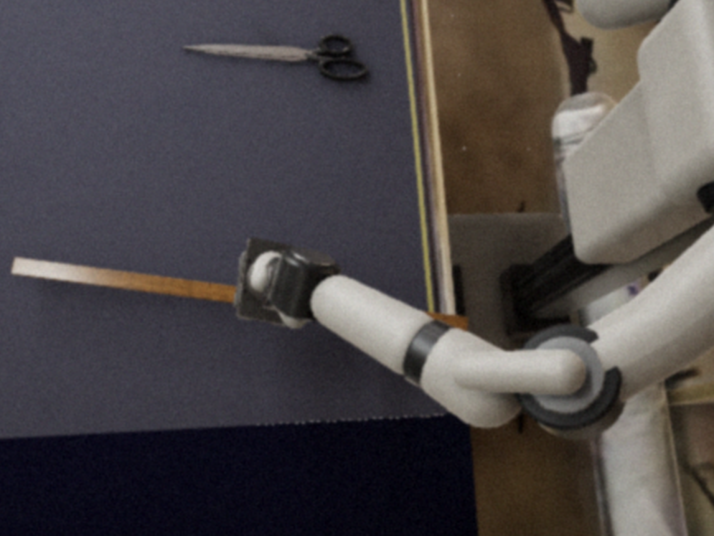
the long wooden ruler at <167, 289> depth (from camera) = 992 millimetres
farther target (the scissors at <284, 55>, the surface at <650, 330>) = The scissors at <284, 55>
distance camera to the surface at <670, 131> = 750 millimetres
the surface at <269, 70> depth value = 1163 millimetres
